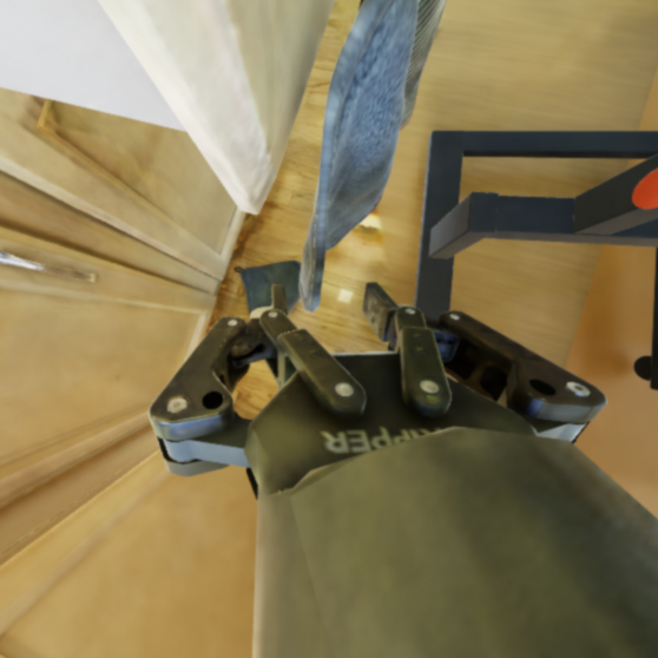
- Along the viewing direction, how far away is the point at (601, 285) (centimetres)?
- About 90.0 centimetres.
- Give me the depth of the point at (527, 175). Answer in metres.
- The depth is 0.885 metres.
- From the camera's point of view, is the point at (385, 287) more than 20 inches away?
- Yes.
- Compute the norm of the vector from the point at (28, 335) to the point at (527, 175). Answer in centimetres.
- My estimate is 121.9 centimetres.
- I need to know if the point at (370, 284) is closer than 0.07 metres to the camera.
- No.
